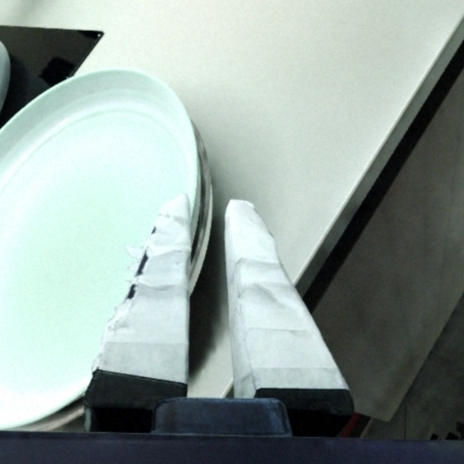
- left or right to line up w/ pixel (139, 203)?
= left
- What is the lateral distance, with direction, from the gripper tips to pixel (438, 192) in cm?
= right 17
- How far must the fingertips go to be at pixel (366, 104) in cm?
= 10
